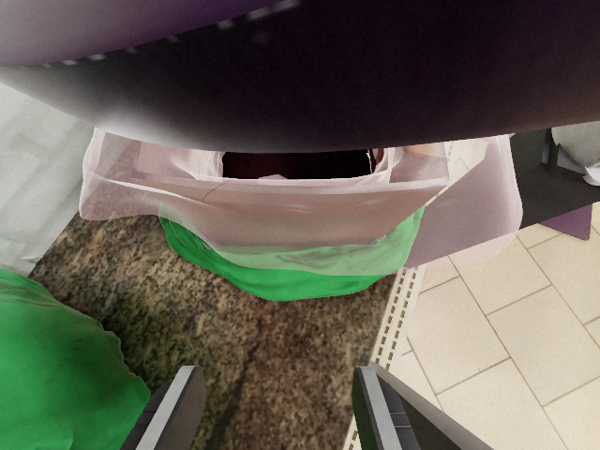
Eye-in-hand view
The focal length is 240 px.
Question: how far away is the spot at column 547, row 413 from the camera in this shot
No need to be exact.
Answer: approx. 42 in

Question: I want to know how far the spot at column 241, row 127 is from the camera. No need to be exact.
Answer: approx. 3 in

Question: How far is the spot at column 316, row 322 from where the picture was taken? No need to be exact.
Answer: approx. 14 in

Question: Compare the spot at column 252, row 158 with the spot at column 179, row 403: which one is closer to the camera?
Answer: the spot at column 179, row 403

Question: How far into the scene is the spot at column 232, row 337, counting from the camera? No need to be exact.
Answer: approx. 13 in

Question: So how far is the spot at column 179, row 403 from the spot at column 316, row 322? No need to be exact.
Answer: approx. 11 in

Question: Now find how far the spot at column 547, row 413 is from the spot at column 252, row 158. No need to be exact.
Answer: approx. 65 in

